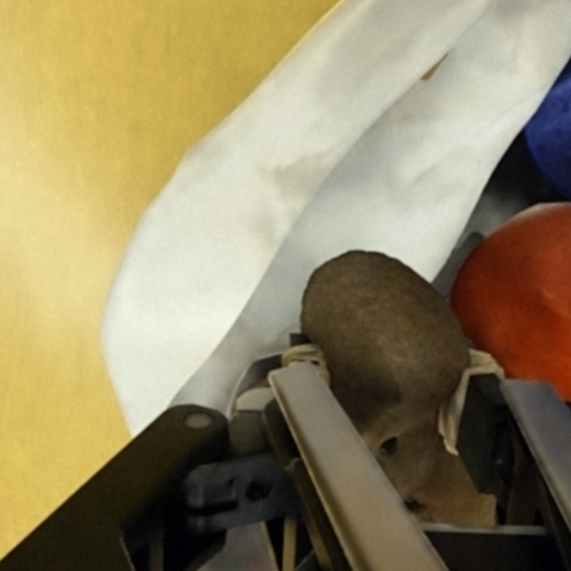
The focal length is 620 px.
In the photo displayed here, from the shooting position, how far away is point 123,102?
0.276 meters

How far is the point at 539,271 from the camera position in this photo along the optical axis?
205 mm

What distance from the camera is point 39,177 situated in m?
0.293

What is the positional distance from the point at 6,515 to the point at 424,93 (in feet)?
1.167

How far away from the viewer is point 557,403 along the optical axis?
0.115m

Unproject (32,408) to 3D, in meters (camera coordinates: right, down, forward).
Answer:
(-0.145, 0.069, 0.352)

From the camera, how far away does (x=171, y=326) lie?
0.174m

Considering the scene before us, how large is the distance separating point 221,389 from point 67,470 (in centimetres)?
18.7

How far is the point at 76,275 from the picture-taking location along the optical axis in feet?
1.031

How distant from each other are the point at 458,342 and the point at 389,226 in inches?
2.89

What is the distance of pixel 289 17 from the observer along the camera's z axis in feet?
0.846

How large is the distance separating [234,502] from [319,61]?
0.104 m

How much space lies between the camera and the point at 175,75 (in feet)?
0.885

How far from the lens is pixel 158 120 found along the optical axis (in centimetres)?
27.9

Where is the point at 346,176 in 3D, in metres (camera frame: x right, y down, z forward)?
(0.019, -0.035, 0.198)

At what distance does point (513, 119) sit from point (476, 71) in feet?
0.070

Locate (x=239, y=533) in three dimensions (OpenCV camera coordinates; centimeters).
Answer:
(-2.0, 10.5, 26.9)
